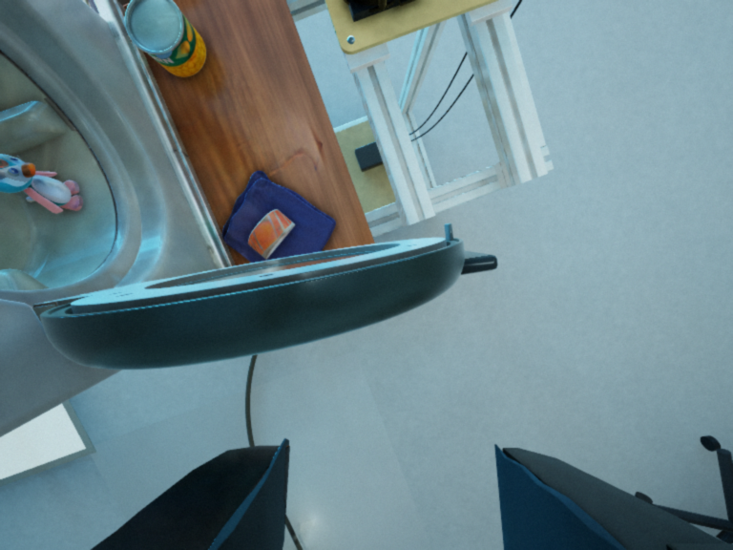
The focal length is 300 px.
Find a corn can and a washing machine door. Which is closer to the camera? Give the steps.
Corn can: at (151, 33), depth ≈ 35.1 cm
Washing machine door: at (312, 311), depth ≈ 10.3 cm
Depths: 10.3 < 35.1
Closer to the camera: washing machine door
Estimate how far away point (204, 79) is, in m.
0.406
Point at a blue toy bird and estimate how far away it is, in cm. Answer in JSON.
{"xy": [11, 166], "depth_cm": 25.8}
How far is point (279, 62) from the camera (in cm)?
40.4
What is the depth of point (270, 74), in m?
0.406
